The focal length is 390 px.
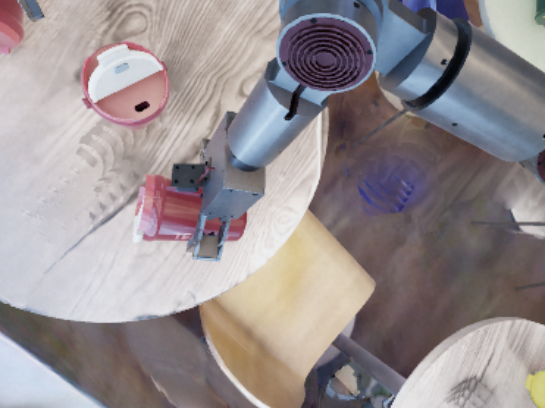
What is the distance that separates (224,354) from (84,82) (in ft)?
1.812

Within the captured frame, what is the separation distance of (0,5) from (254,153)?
1.143 feet

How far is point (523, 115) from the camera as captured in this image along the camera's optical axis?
27.3 centimetres

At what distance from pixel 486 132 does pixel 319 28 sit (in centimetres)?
15.8

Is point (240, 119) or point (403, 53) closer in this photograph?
point (403, 53)

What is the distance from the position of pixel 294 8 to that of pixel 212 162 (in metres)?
0.206

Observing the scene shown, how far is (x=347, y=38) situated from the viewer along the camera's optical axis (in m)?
0.221

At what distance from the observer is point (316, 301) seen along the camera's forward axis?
967mm

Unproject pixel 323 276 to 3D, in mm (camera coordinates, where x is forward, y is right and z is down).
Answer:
(968, 134, 182)

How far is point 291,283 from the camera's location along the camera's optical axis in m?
0.948

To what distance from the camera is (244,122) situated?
306mm

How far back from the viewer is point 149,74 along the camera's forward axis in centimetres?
42.3

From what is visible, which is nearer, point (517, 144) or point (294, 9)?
point (294, 9)

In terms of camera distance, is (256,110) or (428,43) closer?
(428,43)

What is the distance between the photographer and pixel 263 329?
927 millimetres

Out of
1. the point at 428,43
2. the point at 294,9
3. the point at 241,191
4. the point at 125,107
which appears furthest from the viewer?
the point at 125,107

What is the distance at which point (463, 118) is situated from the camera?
0.907ft

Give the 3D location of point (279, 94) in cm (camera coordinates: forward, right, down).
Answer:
(26.8, 0.7, -7.5)

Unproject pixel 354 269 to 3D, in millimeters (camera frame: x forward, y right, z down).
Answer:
(1000, 219, 169)

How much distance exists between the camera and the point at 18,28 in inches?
18.23

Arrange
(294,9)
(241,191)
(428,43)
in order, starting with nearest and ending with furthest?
(294,9), (428,43), (241,191)

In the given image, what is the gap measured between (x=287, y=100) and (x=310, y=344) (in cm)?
81.9

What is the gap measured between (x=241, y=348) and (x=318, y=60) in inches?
28.44
